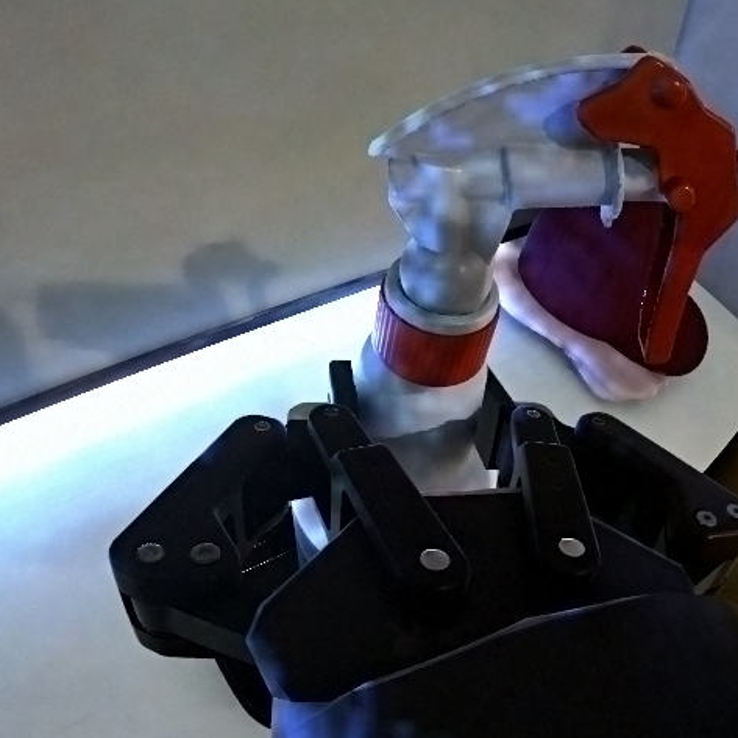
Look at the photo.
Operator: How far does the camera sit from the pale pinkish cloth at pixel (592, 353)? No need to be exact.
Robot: 51 cm.
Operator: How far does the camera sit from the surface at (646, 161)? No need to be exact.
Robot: 8 cm.
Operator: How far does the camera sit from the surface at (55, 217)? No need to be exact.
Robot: 28 cm.
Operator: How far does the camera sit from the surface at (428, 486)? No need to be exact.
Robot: 16 cm.
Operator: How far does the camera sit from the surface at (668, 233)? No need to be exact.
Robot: 10 cm.
